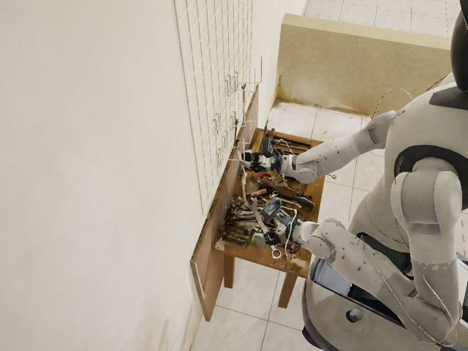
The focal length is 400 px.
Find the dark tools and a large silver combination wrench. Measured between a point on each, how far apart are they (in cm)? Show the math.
Dark tools: at (237, 234), depth ≈ 153.8 cm
Large silver combination wrench: at (262, 227), depth ≈ 154.8 cm
Offset in the image plane ≈ 10.2 cm
Depth offset = 154.8 - 153.8 = 1.0 cm
Distance = sqrt(offset in the image plane^2 + depth offset^2) = sqrt(10.2^2 + 1.0^2) = 10.2 cm
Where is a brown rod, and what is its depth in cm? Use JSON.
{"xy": [305, 144], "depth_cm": 184.8}
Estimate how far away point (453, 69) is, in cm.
86.2
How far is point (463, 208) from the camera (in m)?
1.001
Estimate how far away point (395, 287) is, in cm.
96.7
